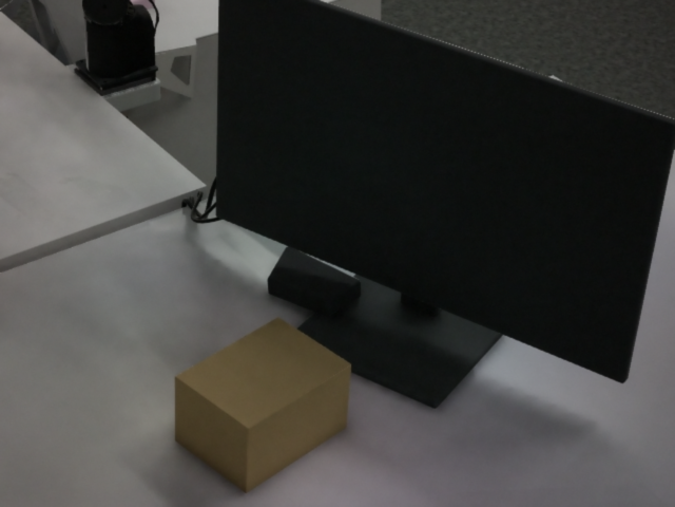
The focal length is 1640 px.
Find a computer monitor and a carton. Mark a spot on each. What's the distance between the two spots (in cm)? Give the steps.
Computer monitor: at (436, 175), depth ≈ 176.8 cm
Carton: at (246, 429), depth ≈ 162.4 cm
Gap across the image ≈ 32.4 cm
Depth gap = 176.8 - 162.4 = 14.4 cm
Straight-line distance = √(gap across the image² + depth gap²) = √(32.4² + 14.4²) = 35.5 cm
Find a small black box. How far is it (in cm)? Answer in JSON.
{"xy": [320, 294], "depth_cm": 190.2}
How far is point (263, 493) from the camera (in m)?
1.675
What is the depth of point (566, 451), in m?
1.753
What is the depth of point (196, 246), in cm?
202.4
